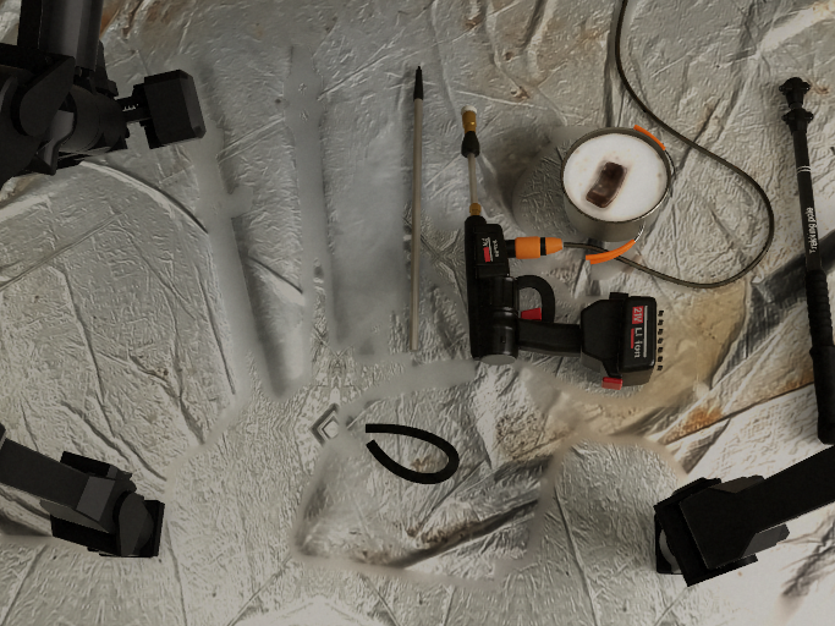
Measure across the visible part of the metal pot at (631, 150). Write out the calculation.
Real size ≈ 14.0 cm
Opposite edges: (595, 129), (640, 235)
Size in pixels = √((640 - 595)² + (235 - 129)²) = 115 px
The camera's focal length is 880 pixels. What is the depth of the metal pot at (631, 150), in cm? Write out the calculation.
Distance from the camera = focal length × real size / size in pixels = 880 × 14.0 / 115 = 107.1 cm
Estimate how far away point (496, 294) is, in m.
1.013
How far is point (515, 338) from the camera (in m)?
1.004
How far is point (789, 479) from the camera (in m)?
0.724
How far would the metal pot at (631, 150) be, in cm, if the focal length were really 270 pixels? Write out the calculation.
Distance from the camera = focal length × real size / size in pixels = 270 × 14.0 / 115 = 32.9 cm
